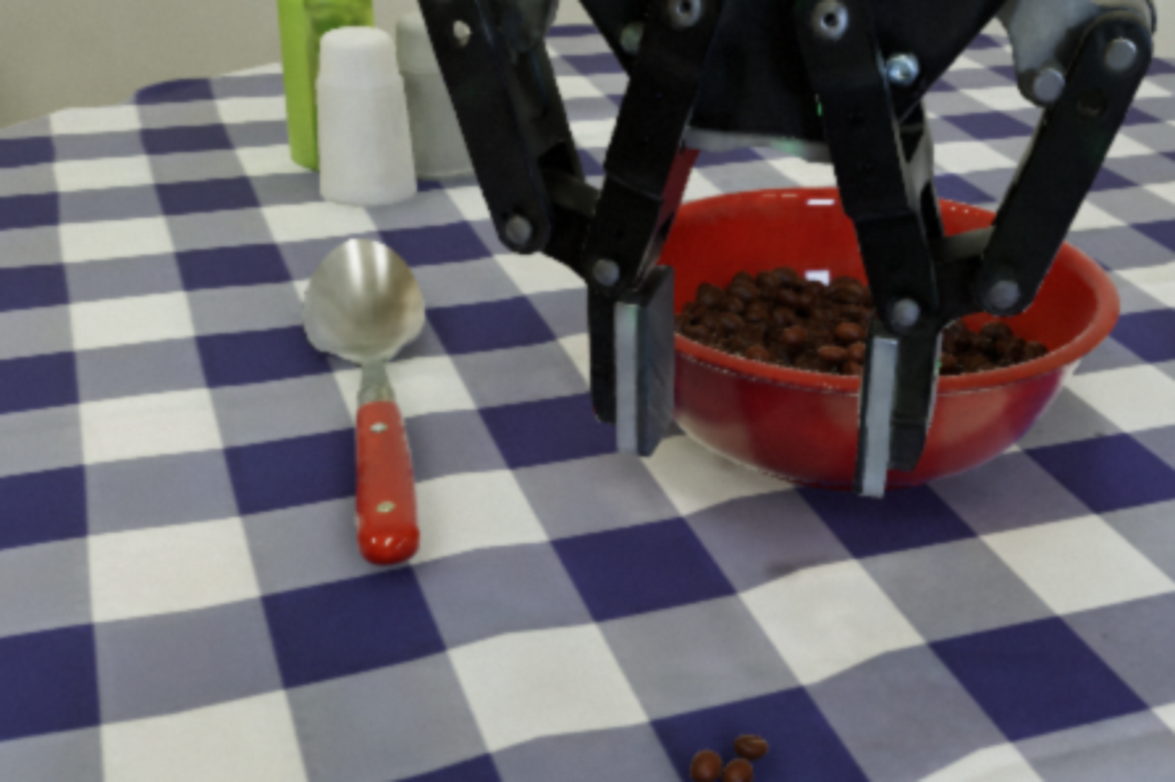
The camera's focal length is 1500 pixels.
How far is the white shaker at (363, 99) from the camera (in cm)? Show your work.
Physical size: about 7.7 cm
Endpoints: (359, 26), (369, 206)
Size in pixels = sqrt((369 - 359)^2 + (206 - 26)^2) = 180 px
Distance = focal length * physical size / size in pixels = 1500 * 7.7 / 180 = 64.2 cm
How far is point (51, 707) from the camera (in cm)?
36.0
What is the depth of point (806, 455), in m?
0.435
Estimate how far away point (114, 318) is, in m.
0.554
